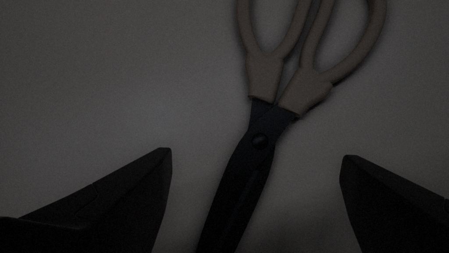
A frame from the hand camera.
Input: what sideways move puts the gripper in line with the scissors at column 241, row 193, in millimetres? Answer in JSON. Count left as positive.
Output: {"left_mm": 4}
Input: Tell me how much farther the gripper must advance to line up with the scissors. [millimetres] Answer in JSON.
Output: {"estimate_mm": 22}
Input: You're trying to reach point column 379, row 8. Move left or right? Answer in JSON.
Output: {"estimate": "right"}
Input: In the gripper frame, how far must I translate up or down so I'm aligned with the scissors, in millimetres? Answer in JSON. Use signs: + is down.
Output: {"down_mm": 26}
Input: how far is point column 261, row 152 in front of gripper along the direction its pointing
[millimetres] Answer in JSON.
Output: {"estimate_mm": 31}
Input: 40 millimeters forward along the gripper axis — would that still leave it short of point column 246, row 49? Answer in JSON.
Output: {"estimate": true}
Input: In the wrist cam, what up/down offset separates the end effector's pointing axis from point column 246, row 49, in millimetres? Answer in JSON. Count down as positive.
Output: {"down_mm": -29}
